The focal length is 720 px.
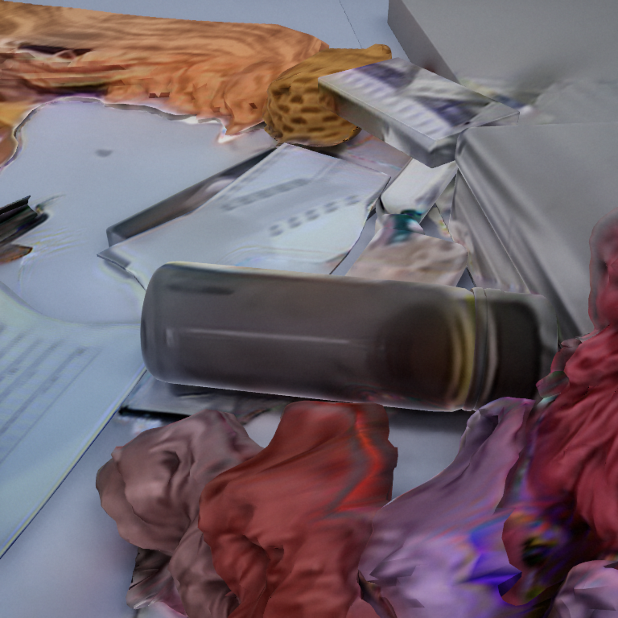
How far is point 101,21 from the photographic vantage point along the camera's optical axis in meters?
0.91

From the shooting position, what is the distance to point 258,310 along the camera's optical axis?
0.38m

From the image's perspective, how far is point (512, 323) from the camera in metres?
0.37

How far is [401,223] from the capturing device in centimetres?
52.4

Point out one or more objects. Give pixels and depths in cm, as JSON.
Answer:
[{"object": "dark brown clip", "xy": [14, 220], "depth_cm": 55.9}, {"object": "grey bottle", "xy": [286, 317], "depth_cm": 37.6}]

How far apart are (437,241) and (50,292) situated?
0.27 m

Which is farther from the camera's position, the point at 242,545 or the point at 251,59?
the point at 251,59

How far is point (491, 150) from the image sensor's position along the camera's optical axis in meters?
0.50

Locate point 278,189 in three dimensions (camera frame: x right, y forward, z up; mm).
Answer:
(-23, 557, 92)

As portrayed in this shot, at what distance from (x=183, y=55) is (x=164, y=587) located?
2.081 feet

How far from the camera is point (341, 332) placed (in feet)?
1.22

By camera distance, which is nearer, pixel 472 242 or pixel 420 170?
pixel 472 242

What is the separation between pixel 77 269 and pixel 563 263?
1.080 feet

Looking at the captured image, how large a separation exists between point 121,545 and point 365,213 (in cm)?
29.1

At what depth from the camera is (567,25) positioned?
80.6 cm

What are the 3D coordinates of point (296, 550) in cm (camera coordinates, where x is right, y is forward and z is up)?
(-0.4, 25.1, -8.4)

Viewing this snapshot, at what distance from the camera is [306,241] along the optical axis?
0.50 meters
